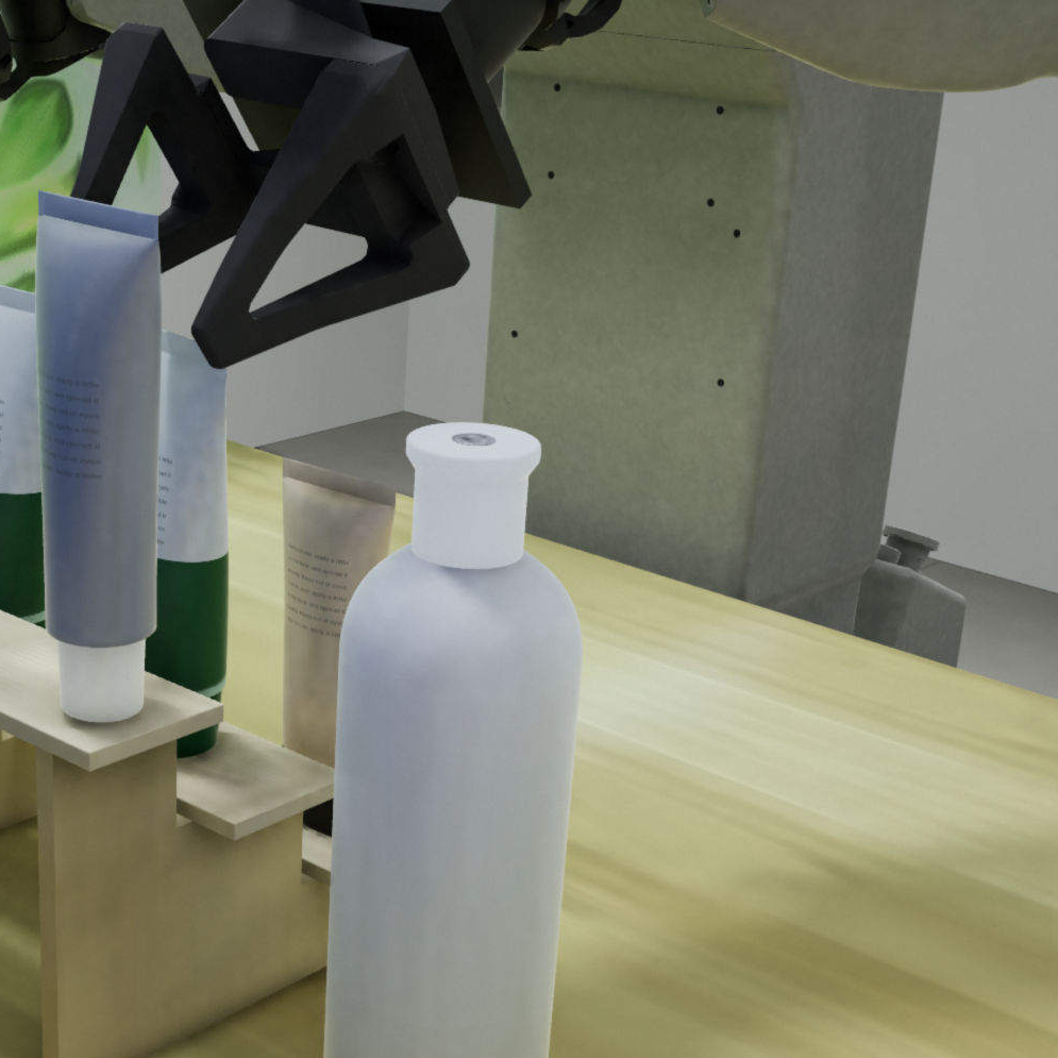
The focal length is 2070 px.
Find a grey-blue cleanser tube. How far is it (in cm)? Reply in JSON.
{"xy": [85, 297], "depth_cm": 51.6}
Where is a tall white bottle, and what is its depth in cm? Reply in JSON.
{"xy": [451, 785], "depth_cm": 51.6}
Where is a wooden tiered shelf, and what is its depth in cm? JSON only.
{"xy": [244, 917], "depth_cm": 64.1}
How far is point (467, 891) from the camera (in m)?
0.528
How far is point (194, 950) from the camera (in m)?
0.628
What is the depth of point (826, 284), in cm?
106.3
